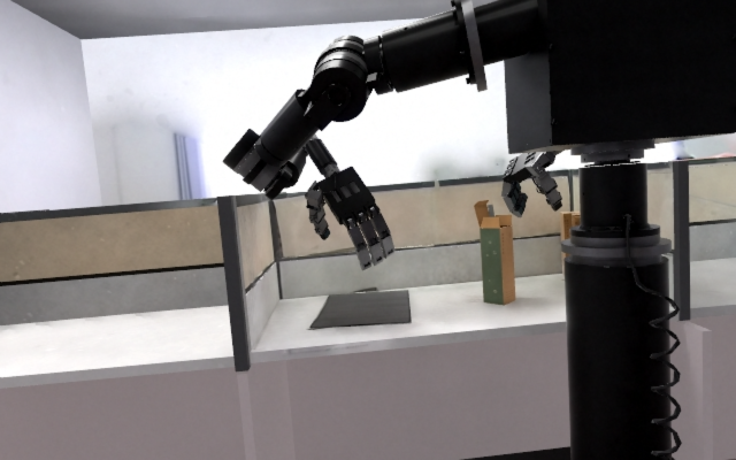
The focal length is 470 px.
Out of the black mat at column 369, row 303 and the spot at pixel column 642, row 239, which one is the farther away?
Options: the black mat at column 369, row 303 | the spot at pixel column 642, row 239

the black mat at column 369, row 303

From the camera, how far is the open cardboard box at column 503, row 289?
Options: 23.5 inches | 105.8 inches | 49.9 inches

49.9 inches

As seen in the photo, which lies farther from the camera: the spot at pixel column 267, row 183 or the spot at pixel column 372, row 319?
Options: the spot at pixel column 372, row 319 | the spot at pixel column 267, row 183

the spot at pixel column 372, row 319

Tell me how far into the scene the spot at pixel column 267, row 129 sits, measured from the camera.
Options: 21.8 inches | 37.6 inches

37.6 inches

Could you work out the distance between the open cardboard box at column 503, row 289 and the black mat at column 369, row 303?
Options: 6.8 inches | 15.0 inches

15.0 inches

Compute the depth of the spot at pixel column 286, row 105 in camera coordinates.
Options: 18.0 inches | 36.2 inches

36.2 inches

